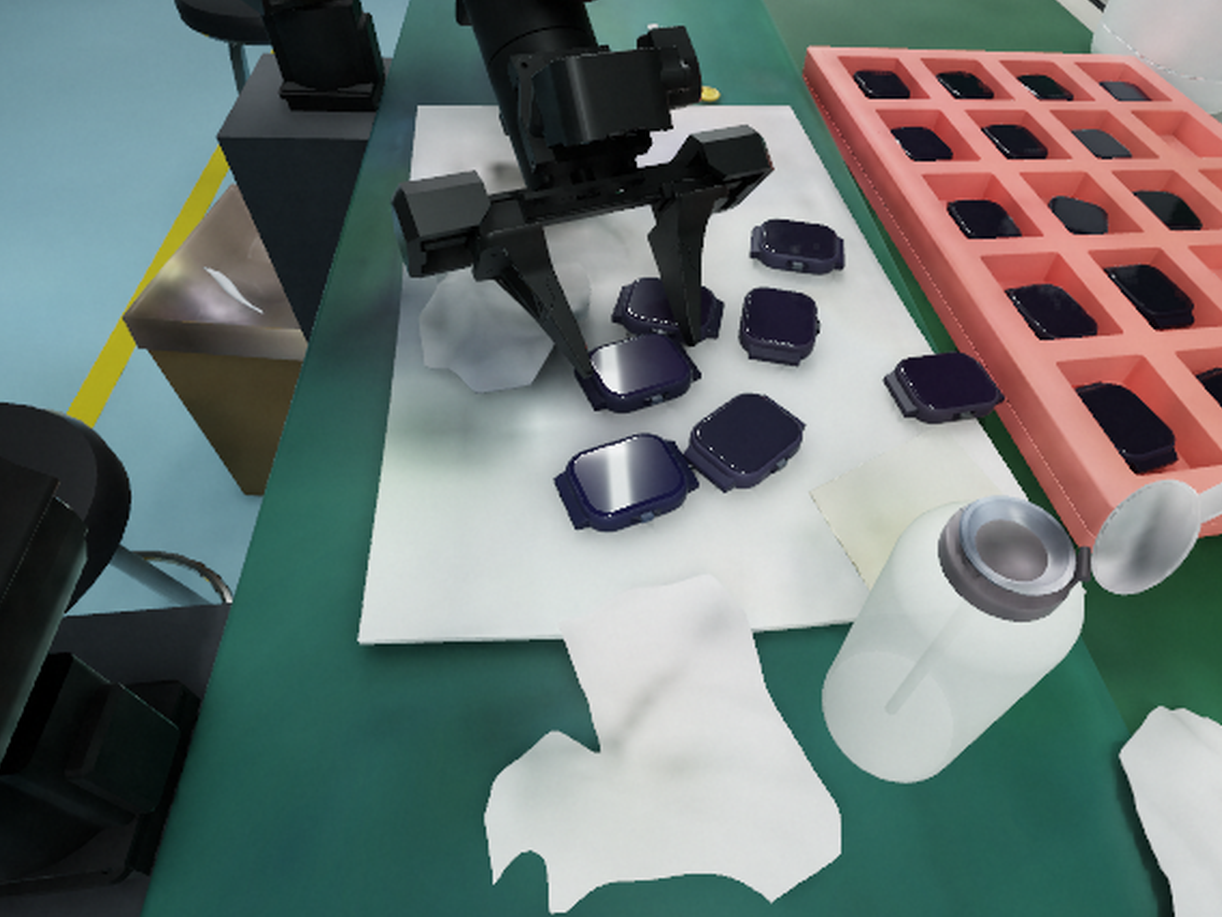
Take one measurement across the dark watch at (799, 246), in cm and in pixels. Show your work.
Actual size ≈ 6.1 cm
Opposite edges: (751, 240), (845, 253)
Size in the image = √((845 − 751)² + (253 − 240)²) = 95 px
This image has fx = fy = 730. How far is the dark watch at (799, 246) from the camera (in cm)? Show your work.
Distance from the camera = focal length × actual size ÷ size in the image = 730 × 6.1 ÷ 95 = 46.9 cm
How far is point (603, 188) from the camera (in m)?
0.359
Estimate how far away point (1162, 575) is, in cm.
16.6
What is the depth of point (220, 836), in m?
0.244
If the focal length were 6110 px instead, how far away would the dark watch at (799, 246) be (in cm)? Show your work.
Distance from the camera = focal length × actual size ÷ size in the image = 6110 × 6.1 ÷ 95 = 392.3 cm
